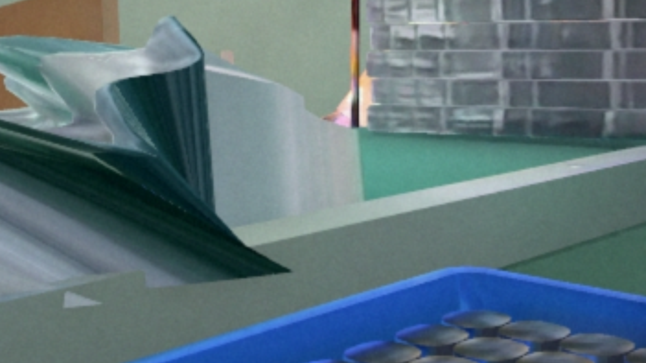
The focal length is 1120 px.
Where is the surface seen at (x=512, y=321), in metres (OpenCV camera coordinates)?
(0.081, 0.060, 0.480)

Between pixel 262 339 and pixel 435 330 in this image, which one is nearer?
pixel 262 339

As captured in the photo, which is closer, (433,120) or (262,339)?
(262,339)

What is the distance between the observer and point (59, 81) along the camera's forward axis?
1.712ft

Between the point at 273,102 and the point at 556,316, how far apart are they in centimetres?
19.2

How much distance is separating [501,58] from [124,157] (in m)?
0.55

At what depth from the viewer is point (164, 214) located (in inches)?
18.01

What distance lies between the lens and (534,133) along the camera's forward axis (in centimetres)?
93.8

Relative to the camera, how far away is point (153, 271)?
0.46 meters

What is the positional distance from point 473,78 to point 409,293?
521mm

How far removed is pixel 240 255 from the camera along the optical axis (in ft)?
1.55

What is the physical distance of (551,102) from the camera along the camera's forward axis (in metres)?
0.94

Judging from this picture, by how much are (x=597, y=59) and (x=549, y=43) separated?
46 millimetres

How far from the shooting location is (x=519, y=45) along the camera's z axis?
0.94m

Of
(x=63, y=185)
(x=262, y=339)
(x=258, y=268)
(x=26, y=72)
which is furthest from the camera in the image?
(x=26, y=72)

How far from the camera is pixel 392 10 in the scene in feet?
3.24

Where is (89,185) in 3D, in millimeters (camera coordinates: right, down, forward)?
(-92, 1, 442)
